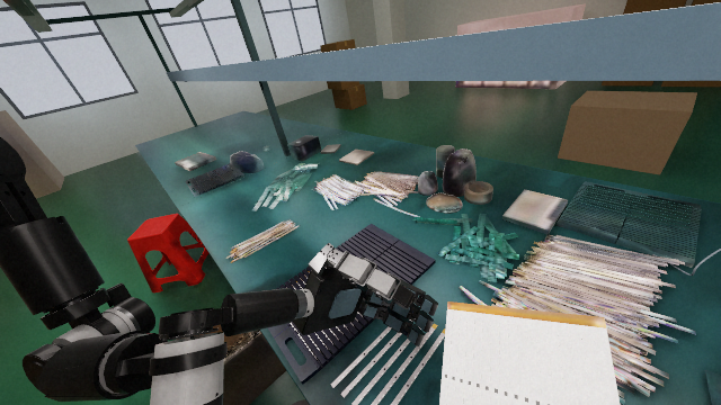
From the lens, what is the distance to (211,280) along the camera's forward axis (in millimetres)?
1944

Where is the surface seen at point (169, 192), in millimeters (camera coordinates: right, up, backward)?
(-1114, 56, -1544)

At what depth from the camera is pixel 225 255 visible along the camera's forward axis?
38.34 inches

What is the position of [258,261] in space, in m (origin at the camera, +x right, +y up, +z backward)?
(-0.354, -0.205, -0.919)

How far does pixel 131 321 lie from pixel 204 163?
1634 millimetres

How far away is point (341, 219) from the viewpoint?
1042 mm

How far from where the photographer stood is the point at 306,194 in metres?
1.262

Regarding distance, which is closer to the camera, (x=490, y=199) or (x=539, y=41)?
(x=539, y=41)

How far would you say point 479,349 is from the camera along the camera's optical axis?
1.079 ft

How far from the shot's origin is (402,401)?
1.684ft

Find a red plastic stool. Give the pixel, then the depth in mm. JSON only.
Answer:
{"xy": [163, 236], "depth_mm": 1767}

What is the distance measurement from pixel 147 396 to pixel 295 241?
122.8cm

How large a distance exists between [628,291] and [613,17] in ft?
1.865

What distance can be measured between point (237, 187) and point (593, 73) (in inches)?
58.16

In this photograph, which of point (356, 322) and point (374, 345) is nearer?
point (374, 345)

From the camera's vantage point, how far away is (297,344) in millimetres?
630

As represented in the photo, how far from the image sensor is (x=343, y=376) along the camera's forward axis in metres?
0.566

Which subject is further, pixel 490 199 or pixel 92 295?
pixel 490 199
